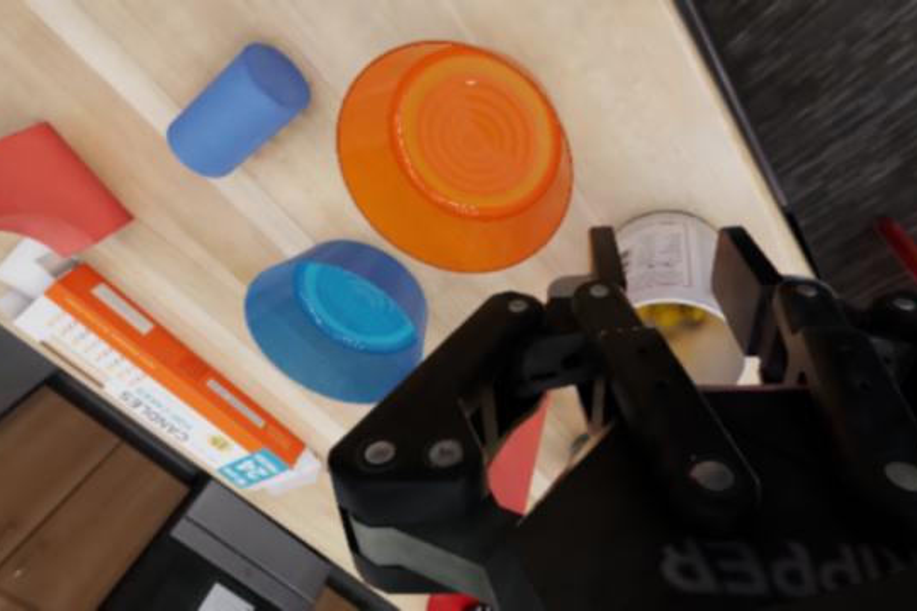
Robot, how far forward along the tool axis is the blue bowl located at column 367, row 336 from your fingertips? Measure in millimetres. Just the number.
189
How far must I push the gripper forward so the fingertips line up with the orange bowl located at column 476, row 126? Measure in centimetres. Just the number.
15.6
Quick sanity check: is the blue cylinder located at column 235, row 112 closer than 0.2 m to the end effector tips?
no
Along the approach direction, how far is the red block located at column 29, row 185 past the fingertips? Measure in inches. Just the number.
6.5
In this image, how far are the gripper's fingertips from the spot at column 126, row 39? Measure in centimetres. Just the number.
33.2
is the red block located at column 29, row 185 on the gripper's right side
no
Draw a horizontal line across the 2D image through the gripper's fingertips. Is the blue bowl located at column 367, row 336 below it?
yes
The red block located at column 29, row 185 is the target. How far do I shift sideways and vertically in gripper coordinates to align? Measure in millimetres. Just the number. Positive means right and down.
-347, 38
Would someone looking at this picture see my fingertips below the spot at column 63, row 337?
no
